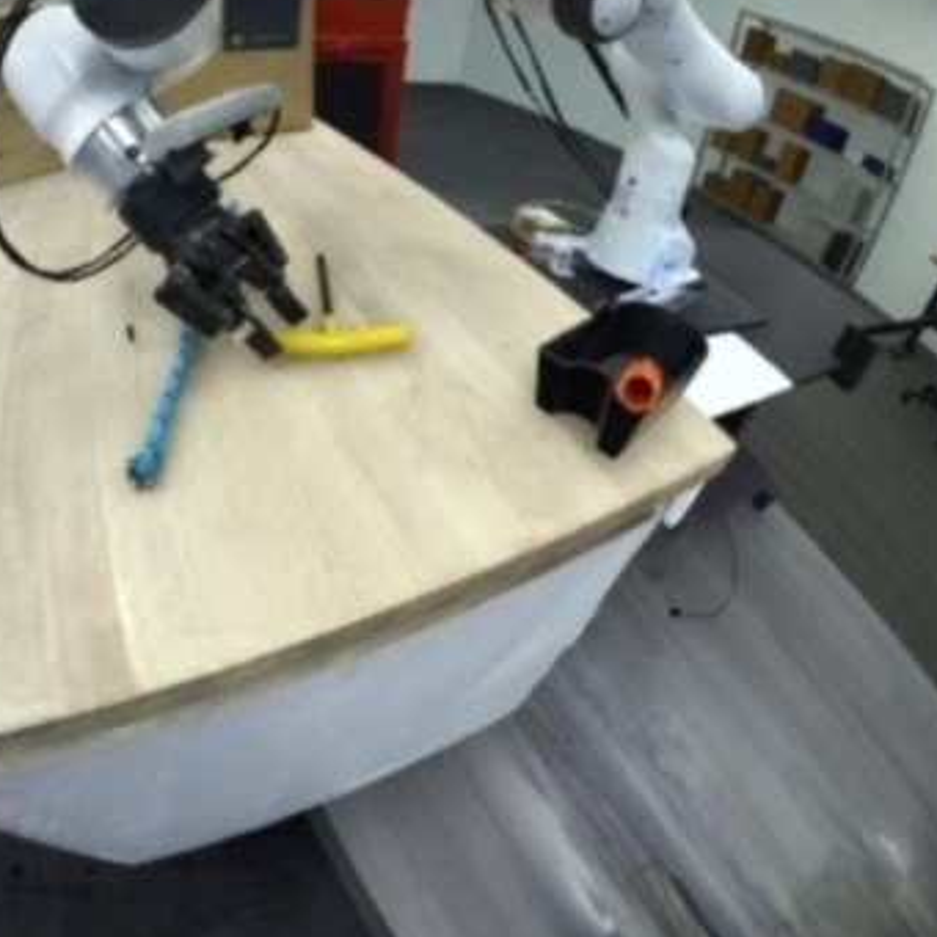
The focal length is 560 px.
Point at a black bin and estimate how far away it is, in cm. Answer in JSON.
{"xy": [582, 348], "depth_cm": 46.0}
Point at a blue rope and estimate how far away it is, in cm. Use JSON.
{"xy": [150, 458], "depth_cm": 33.8}
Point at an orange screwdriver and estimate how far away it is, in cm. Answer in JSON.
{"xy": [646, 384], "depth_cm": 36.3}
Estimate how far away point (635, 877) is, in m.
0.821
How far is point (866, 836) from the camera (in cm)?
83.8
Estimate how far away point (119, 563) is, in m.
0.291
